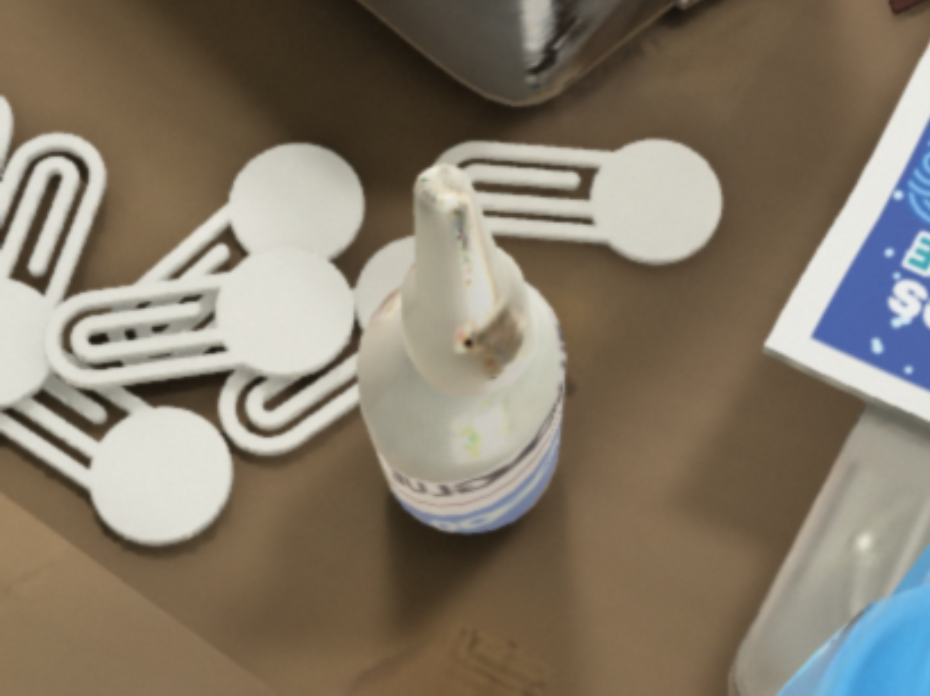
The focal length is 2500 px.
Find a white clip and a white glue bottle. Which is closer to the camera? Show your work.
White clip: pixel (325, 214), depth ~ 57.8 cm
White glue bottle: pixel (495, 481), depth ~ 50.7 cm
Comparison: 50.7 < 57.8
Closer to the camera: white glue bottle
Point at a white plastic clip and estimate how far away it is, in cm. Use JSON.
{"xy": [665, 209], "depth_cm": 58.5}
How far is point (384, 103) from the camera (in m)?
0.594
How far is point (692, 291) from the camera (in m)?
0.581
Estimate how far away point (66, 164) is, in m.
0.576
